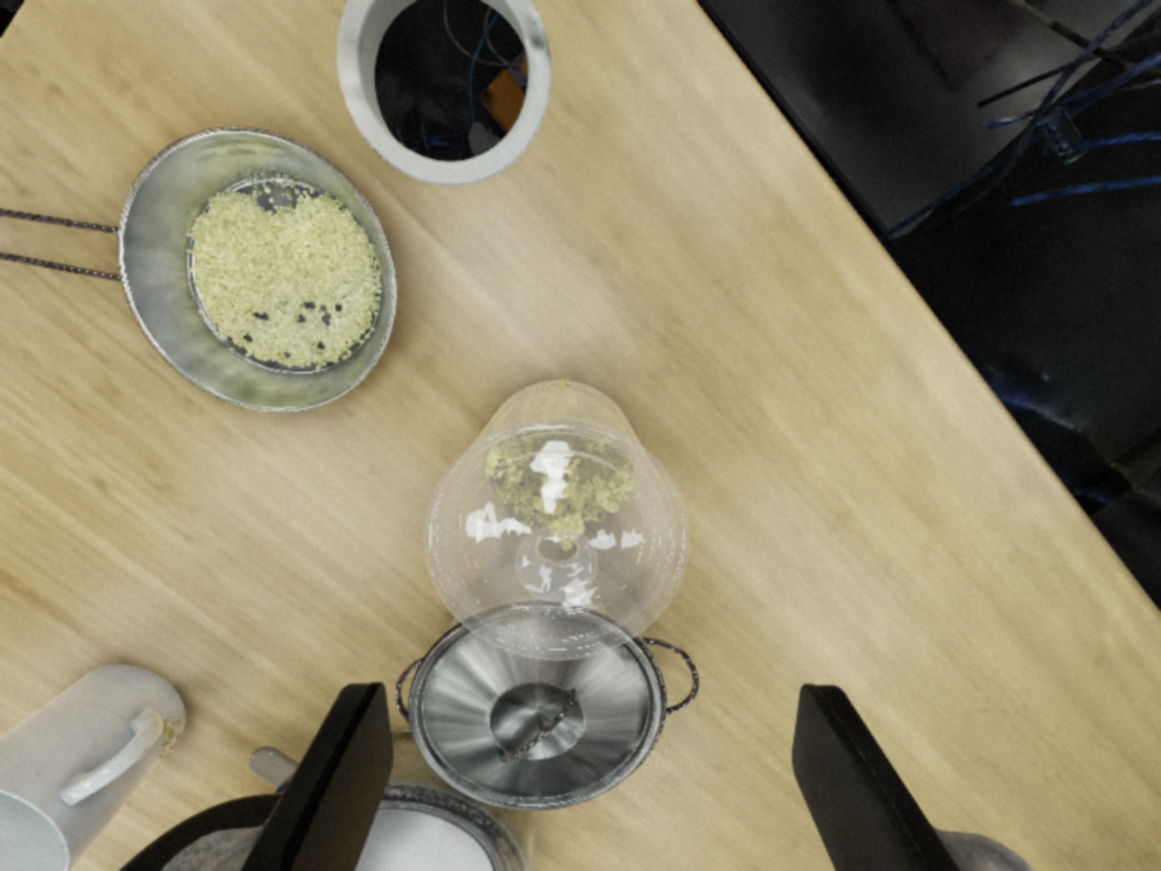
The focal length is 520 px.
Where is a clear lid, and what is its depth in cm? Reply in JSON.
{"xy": [522, 569], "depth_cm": 16.3}
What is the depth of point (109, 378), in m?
0.264
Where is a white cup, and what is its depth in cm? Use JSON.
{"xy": [70, 756], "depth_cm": 25.3}
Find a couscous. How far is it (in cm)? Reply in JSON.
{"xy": [233, 268], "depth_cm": 24.6}
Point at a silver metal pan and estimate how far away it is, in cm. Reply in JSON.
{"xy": [151, 295], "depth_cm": 23.6}
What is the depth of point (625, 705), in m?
0.249
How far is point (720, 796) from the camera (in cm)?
34.5
